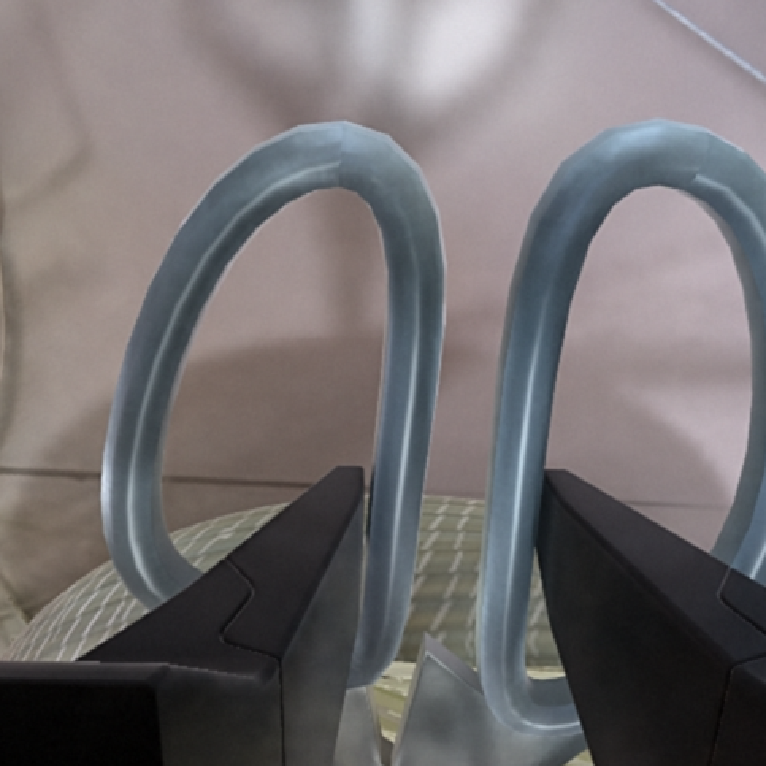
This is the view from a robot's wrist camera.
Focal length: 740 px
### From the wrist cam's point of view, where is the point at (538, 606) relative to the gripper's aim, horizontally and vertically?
Right 4cm; down 8cm.

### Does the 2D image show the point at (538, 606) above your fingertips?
No.

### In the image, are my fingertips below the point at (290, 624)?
No.

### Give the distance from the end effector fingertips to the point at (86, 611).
18cm.

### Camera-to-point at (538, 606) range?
21cm.

